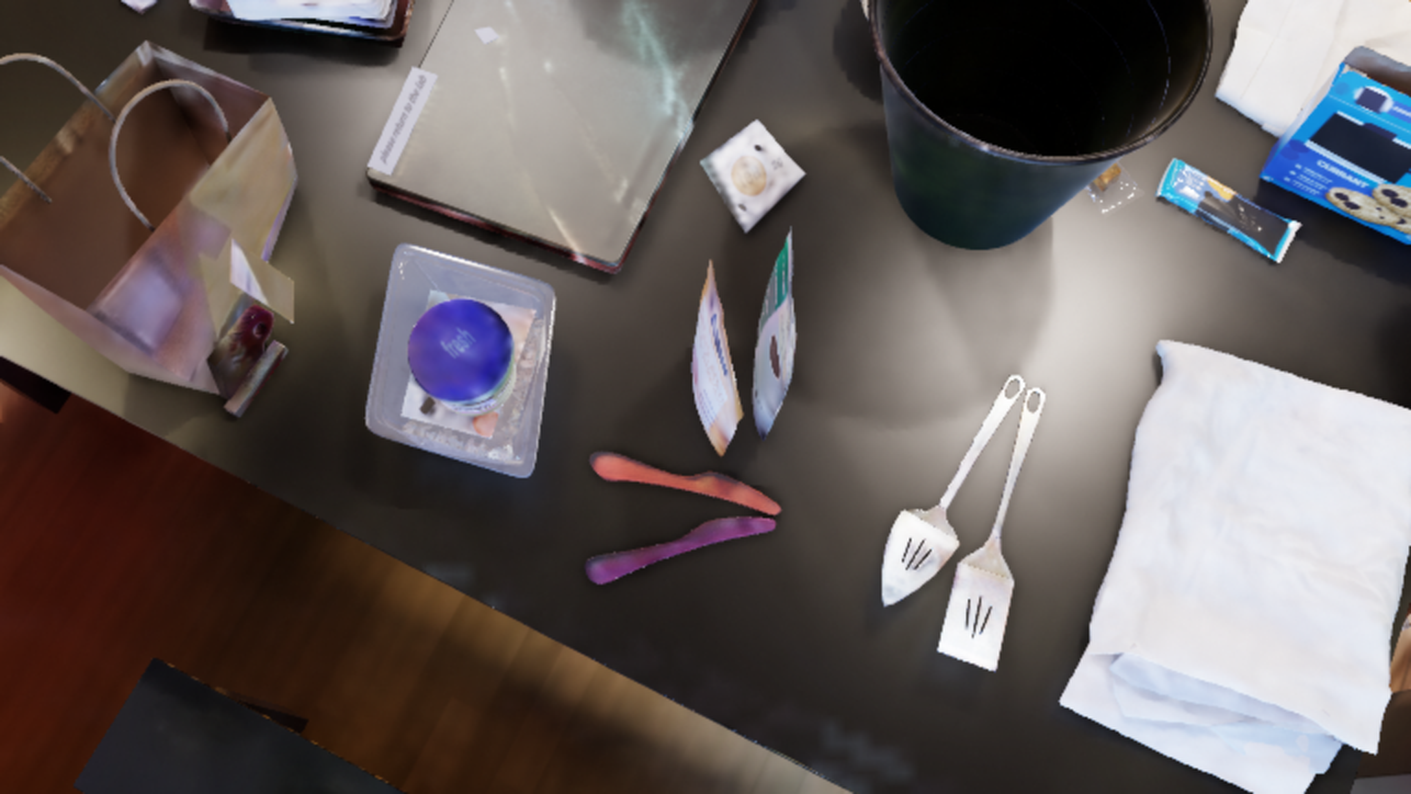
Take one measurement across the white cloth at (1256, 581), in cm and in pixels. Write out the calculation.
True size ≈ 37.6 cm
Opposite edges: (1206, 771), (1311, 381)
Size in pixels = √((1311 − 1206)² + (771 − 381)²) = 404 px
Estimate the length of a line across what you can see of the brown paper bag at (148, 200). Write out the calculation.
True size ≈ 29.2 cm
Opposite edges: (148, 40), (148, 376)
Size in pixels = 376 − 40 = 336 px
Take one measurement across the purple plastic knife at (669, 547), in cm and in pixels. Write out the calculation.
True size ≈ 16.8 cm
Opposite edges: (586, 574), (762, 518)
Size in pixels = √((762 − 586)² + (574 − 518)²) = 185 px
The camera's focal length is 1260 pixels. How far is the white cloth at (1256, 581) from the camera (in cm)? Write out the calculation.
Distance = focal length × true size ÷ size in pixels = 1260 × 37.6 ÷ 404 = 117.3 cm
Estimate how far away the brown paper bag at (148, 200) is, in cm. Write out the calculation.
Distance = focal length × true size ÷ size in pixels = 1260 × 29.2 ÷ 336 = 109.5 cm
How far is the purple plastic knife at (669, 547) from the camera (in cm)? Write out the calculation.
Distance = focal length × true size ÷ size in pixels = 1260 × 16.8 ÷ 185 = 114.4 cm
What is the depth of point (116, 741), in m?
1.39
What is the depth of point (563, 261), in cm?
124.0
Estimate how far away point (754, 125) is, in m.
1.29
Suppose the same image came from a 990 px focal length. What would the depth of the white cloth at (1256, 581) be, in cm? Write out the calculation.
Distance = focal length × true size ÷ size in pixels = 990 × 37.6 ÷ 404 = 92.1 cm
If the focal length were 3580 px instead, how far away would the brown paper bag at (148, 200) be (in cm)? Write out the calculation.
Distance = focal length × true size ÷ size in pixels = 3580 × 29.2 ÷ 336 = 311.1 cm
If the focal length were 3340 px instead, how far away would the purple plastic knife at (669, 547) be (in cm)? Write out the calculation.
Distance = focal length × true size ÷ size in pixels = 3340 × 16.8 ÷ 185 = 303.3 cm
